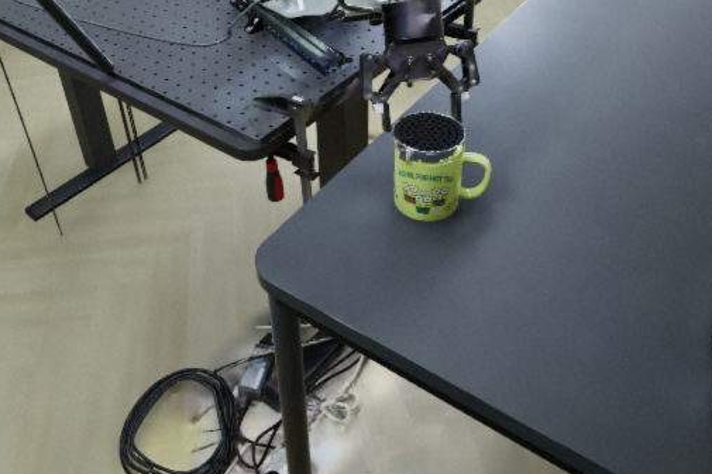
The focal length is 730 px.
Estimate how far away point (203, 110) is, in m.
1.15
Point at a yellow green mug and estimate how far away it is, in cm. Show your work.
Position in the image: (429, 186)
Endpoints: (395, 186), (489, 180)
Size in pixels = sqrt((489 - 395)^2 + (186 - 180)^2) = 94 px
Actual size: about 11.8 cm
Distance = focal length * actual size / size in pixels = 730 * 11.8 / 94 = 91.6 cm
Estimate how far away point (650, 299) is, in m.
0.82
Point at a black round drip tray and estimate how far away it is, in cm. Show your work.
Position in the image: (432, 147)
Endpoints: (393, 136), (465, 136)
Size in pixels = 465 - 393 = 72 px
Actual size: about 8.8 cm
Distance = focal length * actual size / size in pixels = 730 * 8.8 / 72 = 89.2 cm
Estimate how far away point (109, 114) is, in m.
2.57
